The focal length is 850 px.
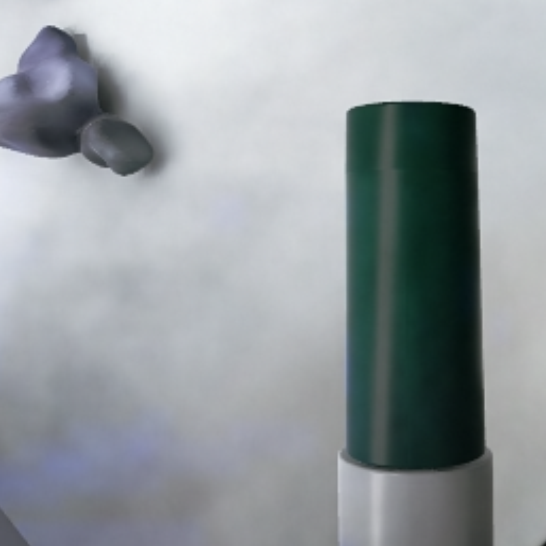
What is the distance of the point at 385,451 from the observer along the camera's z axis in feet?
0.323

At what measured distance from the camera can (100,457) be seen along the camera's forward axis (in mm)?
217

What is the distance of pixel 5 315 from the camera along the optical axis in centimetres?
22.9

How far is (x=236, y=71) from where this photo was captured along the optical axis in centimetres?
19.9

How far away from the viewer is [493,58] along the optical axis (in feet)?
0.565

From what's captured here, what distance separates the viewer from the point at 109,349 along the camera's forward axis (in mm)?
216

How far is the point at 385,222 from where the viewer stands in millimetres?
97

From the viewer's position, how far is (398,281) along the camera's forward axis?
0.318ft
